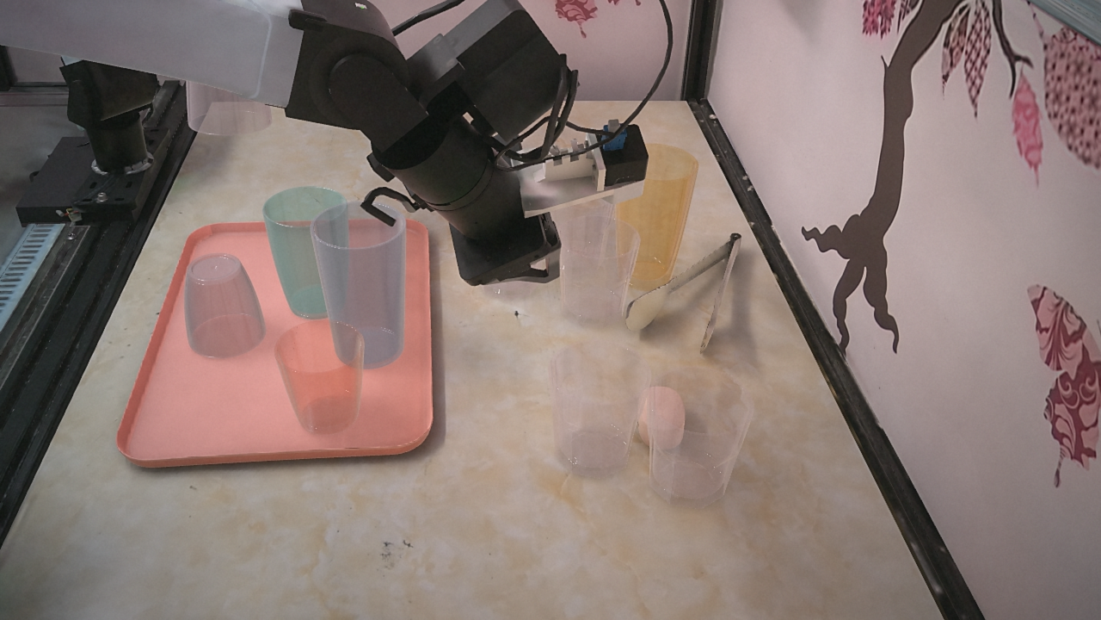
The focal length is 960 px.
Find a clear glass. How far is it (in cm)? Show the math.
Location: (609, 404)
Edge pixels: (574, 473), (607, 341)
Apparent size = √((607 − 574)² + (473 − 341)²) = 136 px
True size ≈ 11.4 cm
Distance = focal length × true size / apparent size = 960 × 11.4 / 136 = 80.5 cm
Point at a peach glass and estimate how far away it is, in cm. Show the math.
Location: (329, 391)
Edge pixels: (319, 320), (319, 434)
Apparent size = 434 − 320 = 114 px
True size ≈ 9.8 cm
Distance = focal length × true size / apparent size = 960 × 9.8 / 114 = 82.5 cm
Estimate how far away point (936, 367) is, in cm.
82.8
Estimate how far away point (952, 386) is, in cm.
80.3
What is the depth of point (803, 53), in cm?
111.9
